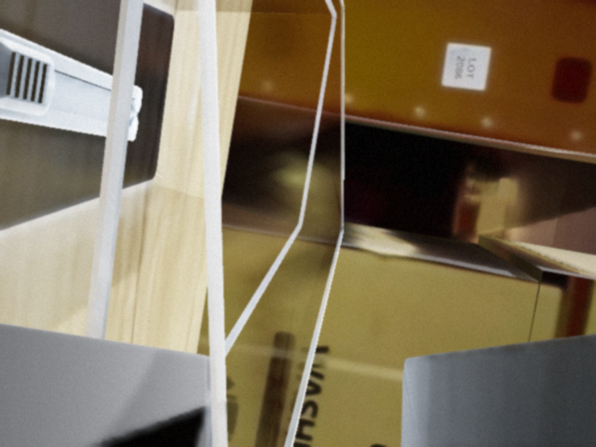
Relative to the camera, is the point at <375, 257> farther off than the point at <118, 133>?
yes

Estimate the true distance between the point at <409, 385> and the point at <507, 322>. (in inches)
39.7 inches

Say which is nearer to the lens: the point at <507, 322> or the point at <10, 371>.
the point at <10, 371>

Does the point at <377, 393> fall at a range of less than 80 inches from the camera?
yes

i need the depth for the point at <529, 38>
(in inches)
38.7 inches

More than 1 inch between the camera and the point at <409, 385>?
yes

